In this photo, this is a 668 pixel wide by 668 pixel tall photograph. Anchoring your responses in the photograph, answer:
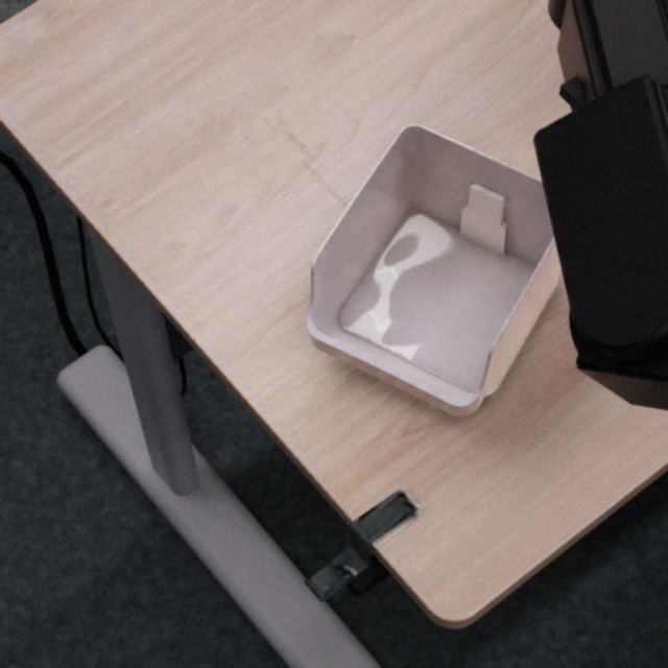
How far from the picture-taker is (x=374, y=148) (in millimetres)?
1555

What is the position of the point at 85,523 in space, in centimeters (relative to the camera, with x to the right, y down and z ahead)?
(-25.0, 19.0, 208.8)

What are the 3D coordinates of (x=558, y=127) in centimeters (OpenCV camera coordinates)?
(13.1, -12.0, 121.1)

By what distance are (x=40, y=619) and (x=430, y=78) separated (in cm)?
75.2

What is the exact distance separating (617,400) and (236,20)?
0.43m

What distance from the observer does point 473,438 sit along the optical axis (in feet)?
4.73

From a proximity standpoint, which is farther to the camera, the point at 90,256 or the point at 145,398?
the point at 90,256

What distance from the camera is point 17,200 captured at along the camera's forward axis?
2266mm

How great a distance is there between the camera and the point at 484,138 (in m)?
1.56

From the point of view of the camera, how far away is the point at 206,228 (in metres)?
1.53

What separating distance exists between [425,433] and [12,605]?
2.429 ft

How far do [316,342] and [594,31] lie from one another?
30.6cm

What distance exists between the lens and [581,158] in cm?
119.2

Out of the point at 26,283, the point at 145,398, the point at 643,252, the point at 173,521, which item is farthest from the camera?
the point at 26,283

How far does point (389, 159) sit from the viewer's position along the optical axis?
1.43 metres

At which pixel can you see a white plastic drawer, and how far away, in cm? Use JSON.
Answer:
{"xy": [425, 308], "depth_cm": 148.5}

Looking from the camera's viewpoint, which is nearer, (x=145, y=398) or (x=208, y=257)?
(x=208, y=257)

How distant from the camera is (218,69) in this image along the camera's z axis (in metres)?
1.59
